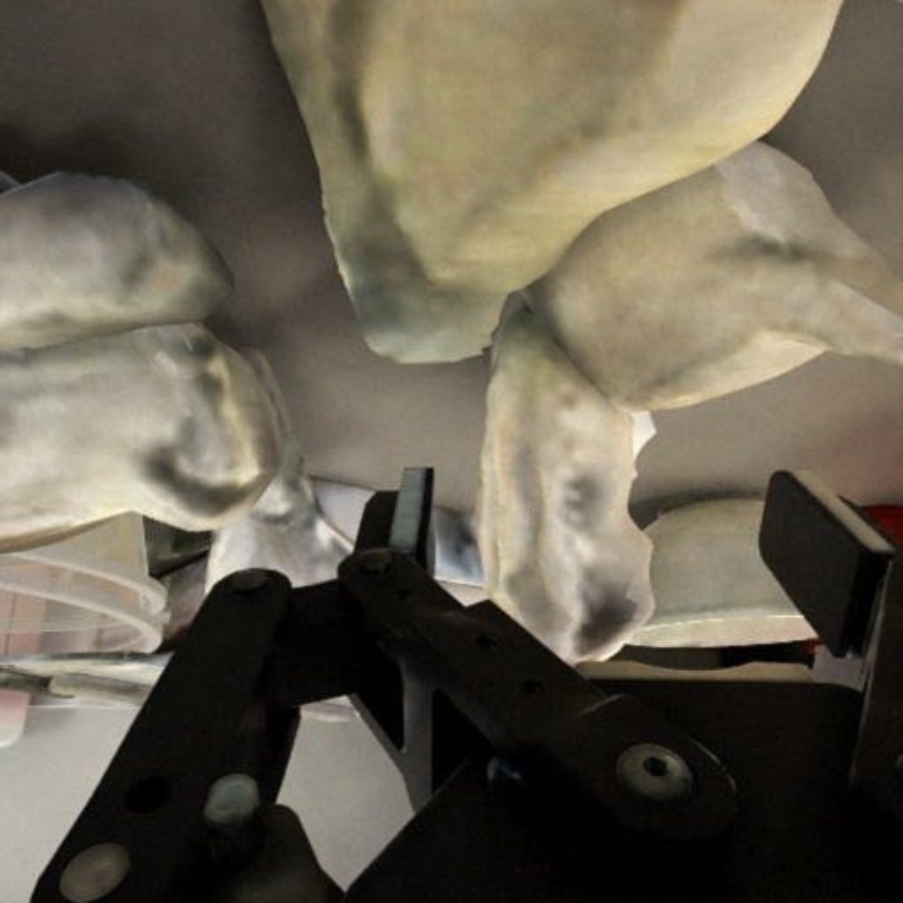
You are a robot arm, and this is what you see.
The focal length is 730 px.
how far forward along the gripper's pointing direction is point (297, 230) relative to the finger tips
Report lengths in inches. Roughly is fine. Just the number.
2
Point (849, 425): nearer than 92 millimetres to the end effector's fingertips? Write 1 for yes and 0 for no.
0
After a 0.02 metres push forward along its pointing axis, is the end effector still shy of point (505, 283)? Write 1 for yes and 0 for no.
0
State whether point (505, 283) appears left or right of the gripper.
left
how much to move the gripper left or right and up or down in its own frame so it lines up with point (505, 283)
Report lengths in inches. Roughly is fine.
left 1; up 2
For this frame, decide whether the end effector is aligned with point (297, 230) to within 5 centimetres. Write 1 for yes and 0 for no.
0
